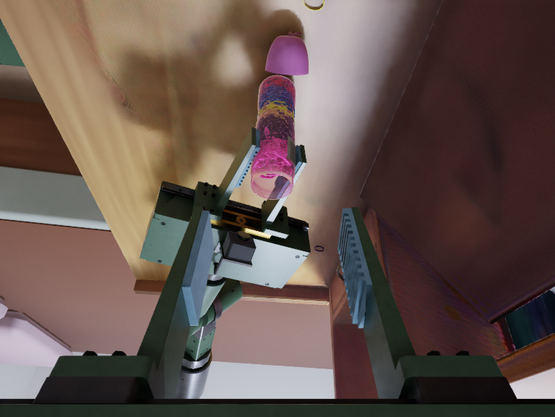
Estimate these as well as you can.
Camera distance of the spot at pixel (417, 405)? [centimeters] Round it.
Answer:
Maybe 9 centimeters.
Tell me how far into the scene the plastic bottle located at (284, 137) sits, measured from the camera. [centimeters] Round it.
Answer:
About 30 centimeters from the camera.
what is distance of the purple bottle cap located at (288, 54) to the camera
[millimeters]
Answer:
Its depth is about 303 millimeters.
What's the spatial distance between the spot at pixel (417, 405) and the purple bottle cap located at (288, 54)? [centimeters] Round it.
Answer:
28 centimeters
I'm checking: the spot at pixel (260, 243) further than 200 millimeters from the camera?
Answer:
Yep.
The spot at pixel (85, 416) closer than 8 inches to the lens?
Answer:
Yep.
